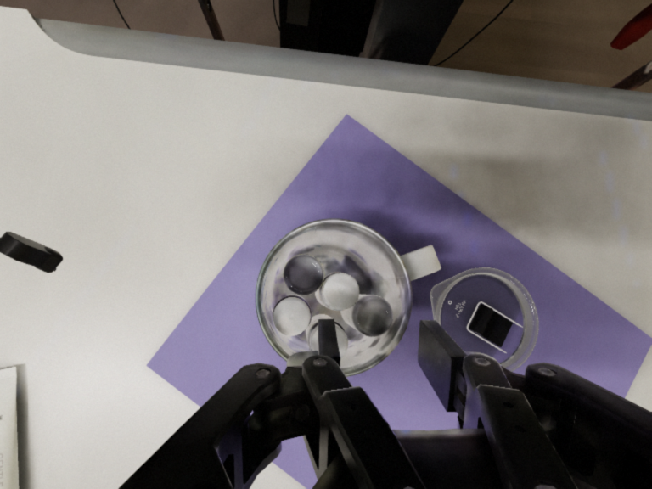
nearer the camera? the surface at (246,123) or the surface at (628,80)
Tell me briefly.
Should be the surface at (246,123).
Is the camera closer to the surface at (535,156) than to the surface at (292,350)? Answer yes or no.
no
how far away is the surface at (162,329) from the camera in this shot
Tell me briefly.
It's roughly 28 centimetres from the lens.
What is the depth value of the surface at (568,10)? Tell me briefly.
Around 119 centimetres.
Estimate depth: the surface at (299,313). Tell me briefly.
Depth: 20 centimetres.
Estimate the distance that separates the surface at (535,156) and the surface at (246,123). Tell me briefly.
Best guess: 26 centimetres.
